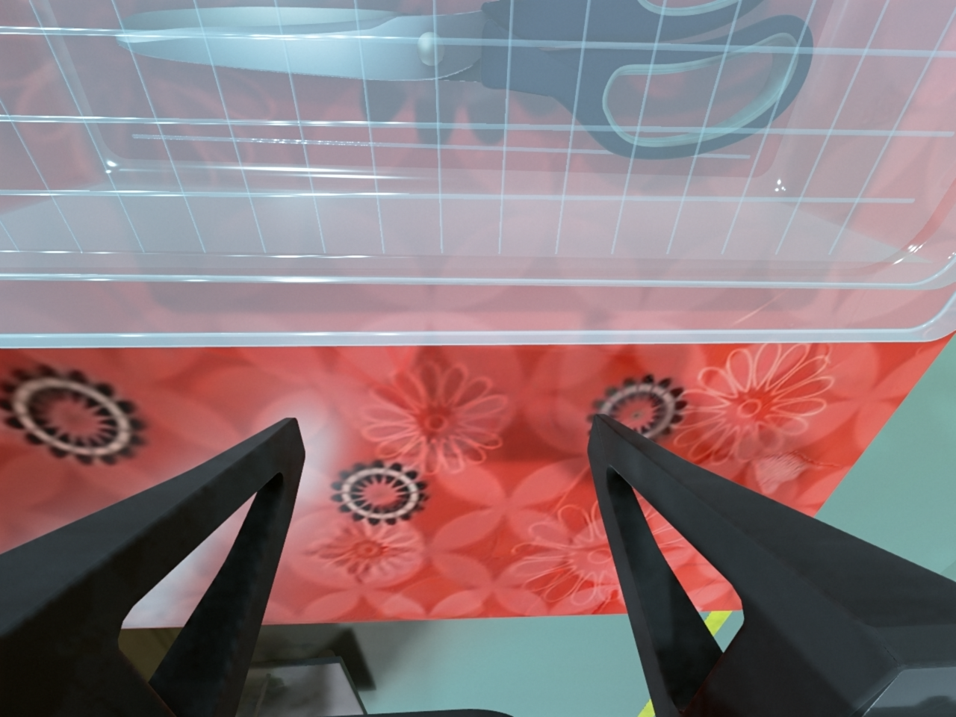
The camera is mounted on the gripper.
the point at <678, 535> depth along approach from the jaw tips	3.3 inches
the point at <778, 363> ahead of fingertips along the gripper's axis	3.2 inches
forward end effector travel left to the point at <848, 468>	3.3 inches
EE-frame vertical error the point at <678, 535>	6.8 inches down
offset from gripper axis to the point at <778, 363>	6.5 inches to the right, 1.3 inches down
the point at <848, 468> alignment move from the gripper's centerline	9.6 inches to the right, 4.5 inches down
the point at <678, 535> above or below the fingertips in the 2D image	below
